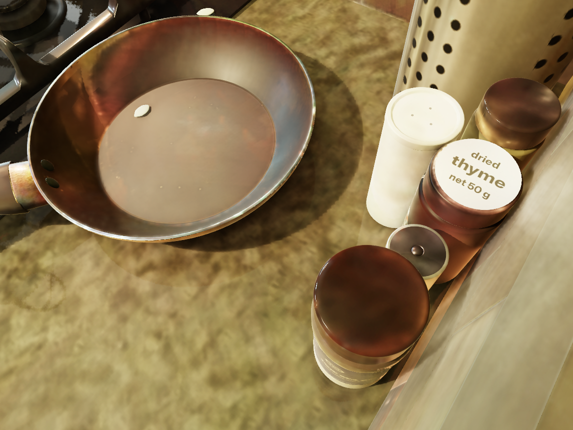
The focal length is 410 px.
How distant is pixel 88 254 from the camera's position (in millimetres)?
286

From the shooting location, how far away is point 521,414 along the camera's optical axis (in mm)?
62

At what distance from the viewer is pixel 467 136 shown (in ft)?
0.750

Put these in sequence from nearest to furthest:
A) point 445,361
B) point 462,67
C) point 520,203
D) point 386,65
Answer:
1. point 445,361
2. point 520,203
3. point 462,67
4. point 386,65

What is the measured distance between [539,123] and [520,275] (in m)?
0.122

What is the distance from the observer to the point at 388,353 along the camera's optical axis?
145mm

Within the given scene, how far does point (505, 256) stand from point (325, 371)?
120 mm

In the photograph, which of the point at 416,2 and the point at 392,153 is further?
the point at 416,2

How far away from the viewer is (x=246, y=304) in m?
0.262

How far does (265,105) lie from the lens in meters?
0.334

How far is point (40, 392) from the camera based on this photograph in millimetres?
244

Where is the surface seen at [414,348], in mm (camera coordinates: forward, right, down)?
(240, 74, 77)

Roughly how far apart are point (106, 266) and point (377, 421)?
0.196 m

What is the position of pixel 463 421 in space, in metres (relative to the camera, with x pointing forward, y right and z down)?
(0.085, 0.036, 0.042)

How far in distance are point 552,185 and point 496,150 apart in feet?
0.187

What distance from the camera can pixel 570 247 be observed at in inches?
3.40

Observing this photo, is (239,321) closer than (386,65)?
Yes
